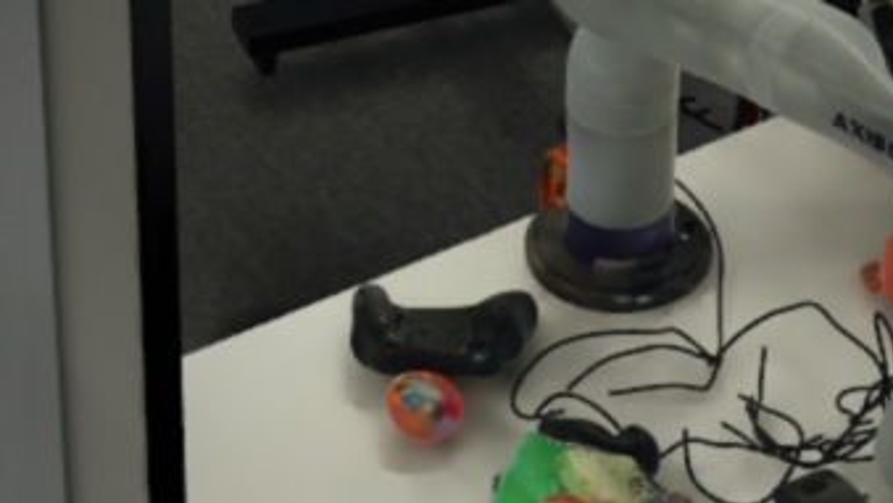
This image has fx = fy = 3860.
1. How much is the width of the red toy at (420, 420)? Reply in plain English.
The red toy at (420, 420) measures 0.06 m across.
